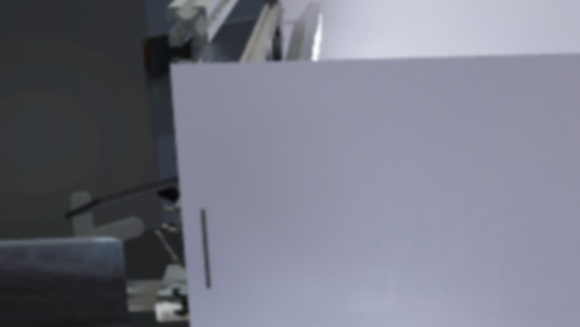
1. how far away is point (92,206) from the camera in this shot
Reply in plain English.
2.56 meters.
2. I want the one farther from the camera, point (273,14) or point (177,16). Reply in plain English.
Point (273,14), by depth.
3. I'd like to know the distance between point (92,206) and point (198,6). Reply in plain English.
I get 1.43 meters.
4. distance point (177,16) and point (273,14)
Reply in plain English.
About 1.12 meters apart.
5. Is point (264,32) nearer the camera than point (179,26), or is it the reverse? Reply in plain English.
Point (179,26) is nearer the lens.
